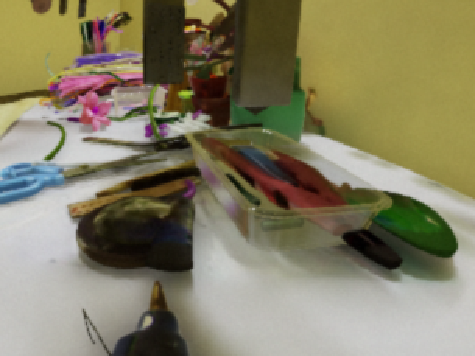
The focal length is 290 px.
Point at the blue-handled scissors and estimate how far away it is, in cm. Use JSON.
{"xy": [41, 176], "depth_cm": 25.4}
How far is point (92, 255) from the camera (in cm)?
15.6
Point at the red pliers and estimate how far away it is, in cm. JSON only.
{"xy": [310, 178], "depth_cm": 22.1}
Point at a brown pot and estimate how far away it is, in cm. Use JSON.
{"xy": [211, 90], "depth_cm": 46.3}
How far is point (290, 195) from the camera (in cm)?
20.4
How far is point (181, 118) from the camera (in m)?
0.495
